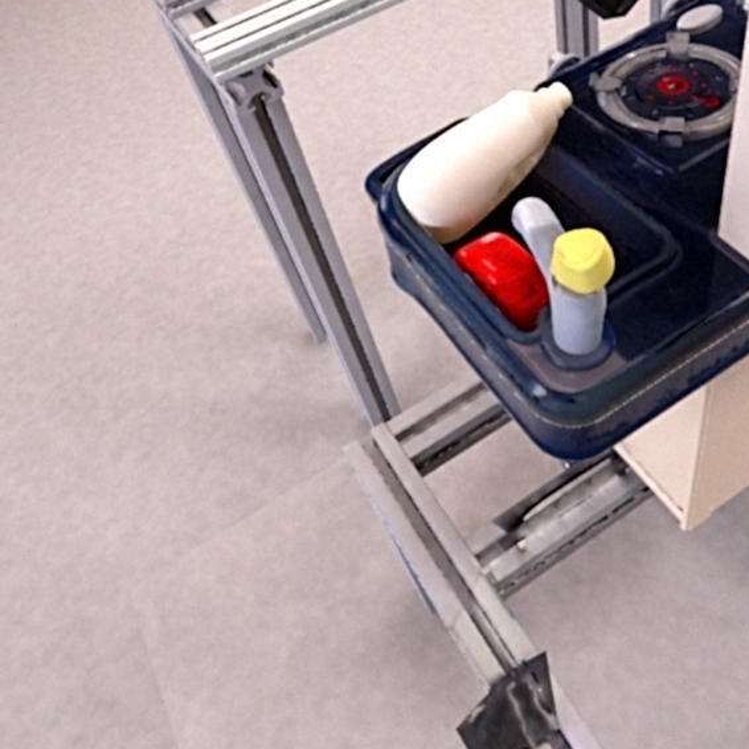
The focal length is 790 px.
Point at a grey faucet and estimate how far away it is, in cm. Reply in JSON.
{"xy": [580, 261], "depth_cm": 29.4}
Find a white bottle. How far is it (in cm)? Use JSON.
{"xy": [466, 171], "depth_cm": 38.4}
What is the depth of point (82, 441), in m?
1.013
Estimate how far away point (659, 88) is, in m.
0.429
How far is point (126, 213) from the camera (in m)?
1.305
